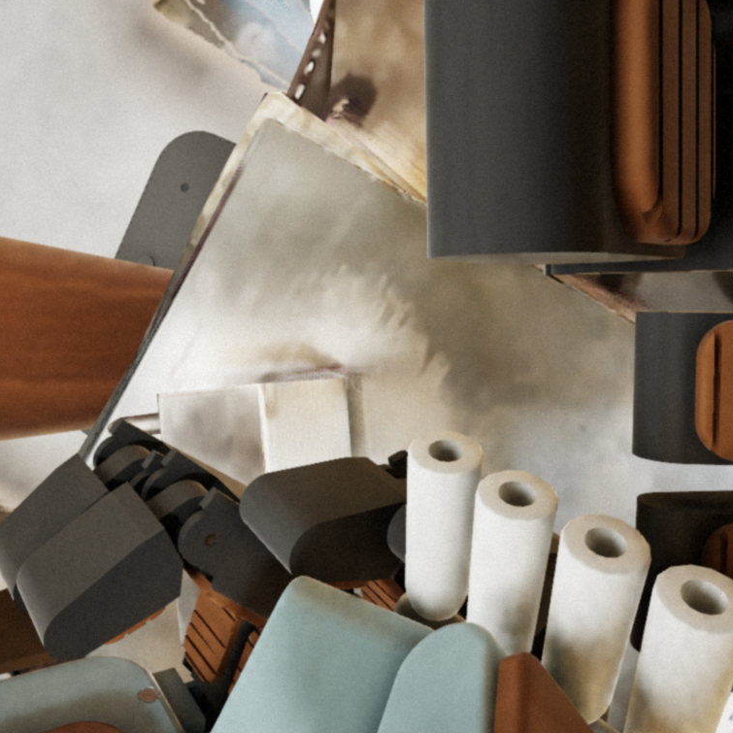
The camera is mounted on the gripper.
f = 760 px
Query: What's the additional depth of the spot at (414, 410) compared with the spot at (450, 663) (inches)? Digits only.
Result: 11.2
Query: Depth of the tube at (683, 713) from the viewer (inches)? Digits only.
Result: 3.0
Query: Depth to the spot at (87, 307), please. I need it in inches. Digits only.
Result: 23.1
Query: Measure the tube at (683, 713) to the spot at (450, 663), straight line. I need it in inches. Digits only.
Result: 0.9
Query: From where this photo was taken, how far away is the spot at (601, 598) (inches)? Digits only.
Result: 3.1
